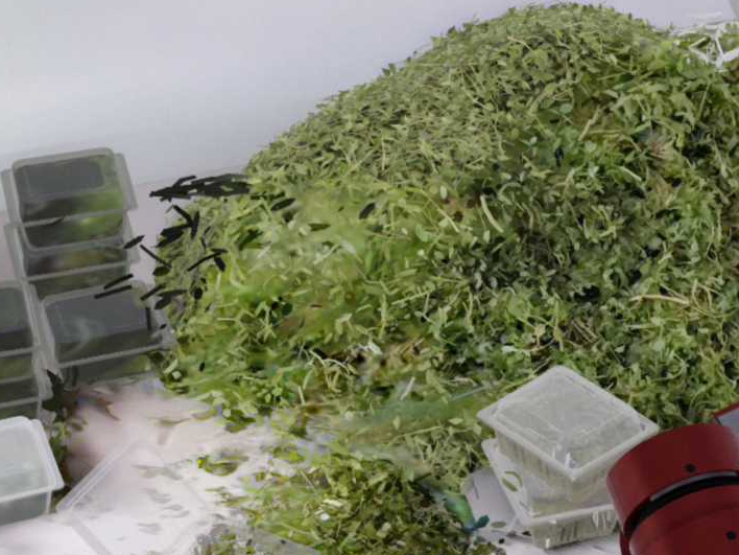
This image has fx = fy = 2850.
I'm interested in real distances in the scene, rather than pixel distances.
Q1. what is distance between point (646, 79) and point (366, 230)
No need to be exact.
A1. I get 1 foot.

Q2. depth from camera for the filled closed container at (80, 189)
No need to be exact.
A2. Estimated at 10 feet.

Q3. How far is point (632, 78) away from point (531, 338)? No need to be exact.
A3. It comes to 1 foot.

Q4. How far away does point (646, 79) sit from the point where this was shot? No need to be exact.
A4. It's about 9 feet away.

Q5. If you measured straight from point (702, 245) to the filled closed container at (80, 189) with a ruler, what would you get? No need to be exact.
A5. Close to 2 feet.

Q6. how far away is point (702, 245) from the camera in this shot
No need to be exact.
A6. Close to 9 feet.

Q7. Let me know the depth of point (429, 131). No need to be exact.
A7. I'd estimate 9 feet.

